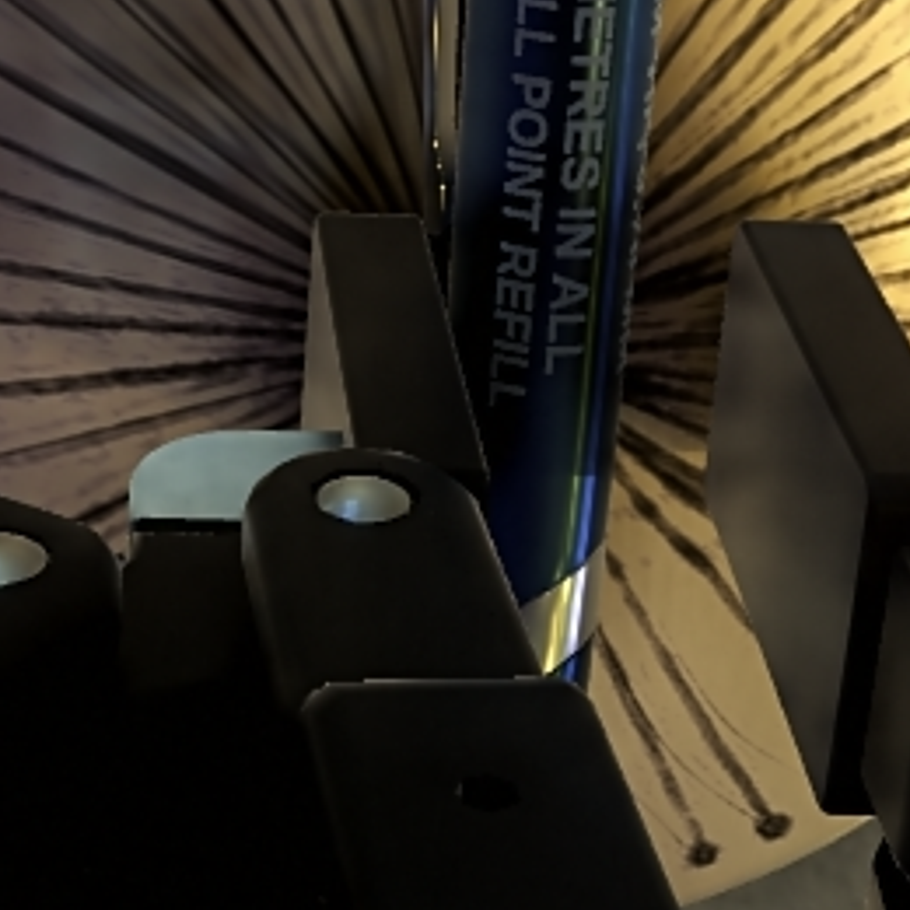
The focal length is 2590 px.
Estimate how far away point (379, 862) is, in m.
0.10
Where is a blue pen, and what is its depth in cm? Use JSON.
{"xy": [537, 257], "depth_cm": 16.4}
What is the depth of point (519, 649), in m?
0.12
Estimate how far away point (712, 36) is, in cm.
17.0
